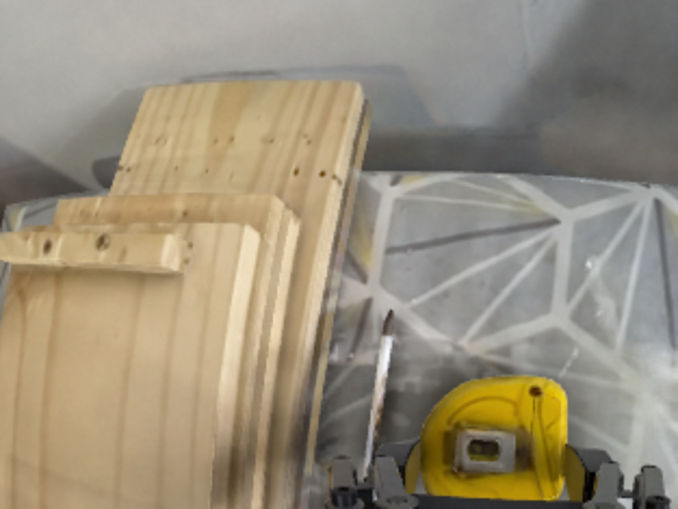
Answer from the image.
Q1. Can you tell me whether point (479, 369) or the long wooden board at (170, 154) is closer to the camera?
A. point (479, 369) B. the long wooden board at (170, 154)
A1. A. point (479, 369)

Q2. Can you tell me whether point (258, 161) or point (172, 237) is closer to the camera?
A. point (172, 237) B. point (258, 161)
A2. A. point (172, 237)

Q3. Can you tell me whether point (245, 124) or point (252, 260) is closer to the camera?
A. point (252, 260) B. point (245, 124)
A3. A. point (252, 260)

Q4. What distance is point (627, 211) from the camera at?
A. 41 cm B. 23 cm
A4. B. 23 cm

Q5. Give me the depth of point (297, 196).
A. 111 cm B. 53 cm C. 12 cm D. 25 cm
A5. D. 25 cm

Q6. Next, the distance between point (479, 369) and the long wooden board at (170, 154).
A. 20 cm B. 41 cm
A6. A. 20 cm

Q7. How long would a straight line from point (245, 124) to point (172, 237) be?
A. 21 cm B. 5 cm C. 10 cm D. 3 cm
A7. C. 10 cm

